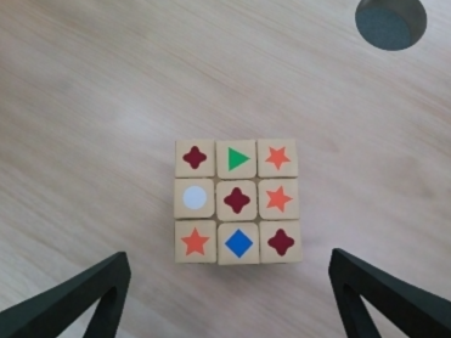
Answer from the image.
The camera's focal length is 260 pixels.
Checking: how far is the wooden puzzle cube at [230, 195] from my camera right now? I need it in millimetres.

Along the camera's viewing axis, the wooden puzzle cube at [230, 195] is 116 mm out.

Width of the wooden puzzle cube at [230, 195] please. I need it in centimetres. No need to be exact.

The breadth of the wooden puzzle cube at [230, 195] is about 6 cm.

